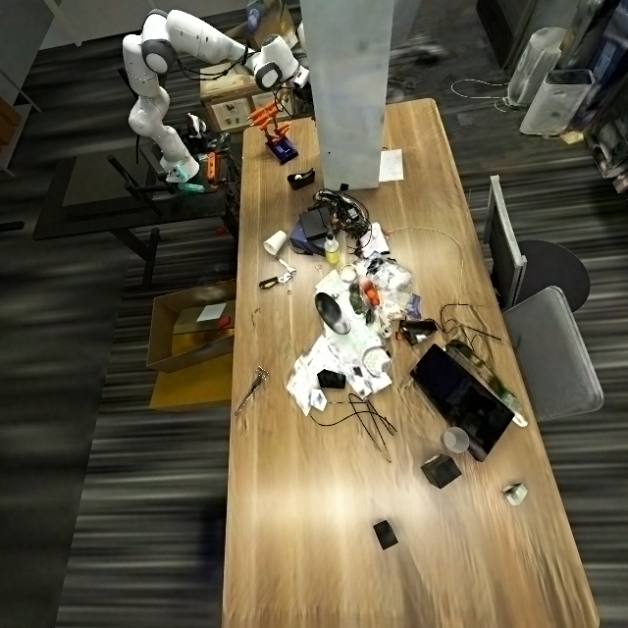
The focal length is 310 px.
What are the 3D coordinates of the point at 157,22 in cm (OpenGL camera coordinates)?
(-55.3, 103.2, -108.4)

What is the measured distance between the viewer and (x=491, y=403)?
1.175 metres

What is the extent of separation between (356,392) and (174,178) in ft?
4.859

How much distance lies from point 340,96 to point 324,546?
1733 millimetres

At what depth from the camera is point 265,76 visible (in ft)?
3.979

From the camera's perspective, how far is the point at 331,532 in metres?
1.139

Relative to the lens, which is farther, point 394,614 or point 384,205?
point 384,205

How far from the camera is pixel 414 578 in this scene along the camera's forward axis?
1059 millimetres

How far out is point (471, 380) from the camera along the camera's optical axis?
121.6 cm

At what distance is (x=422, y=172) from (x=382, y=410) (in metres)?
1.289

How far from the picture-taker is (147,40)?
1.062m

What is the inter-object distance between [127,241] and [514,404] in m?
2.542

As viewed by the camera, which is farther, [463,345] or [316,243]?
[316,243]

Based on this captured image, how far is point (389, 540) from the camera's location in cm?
102.8

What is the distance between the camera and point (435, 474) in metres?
1.028

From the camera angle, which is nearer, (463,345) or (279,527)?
(279,527)

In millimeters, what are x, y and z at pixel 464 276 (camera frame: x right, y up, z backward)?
(705, 177, -1434)
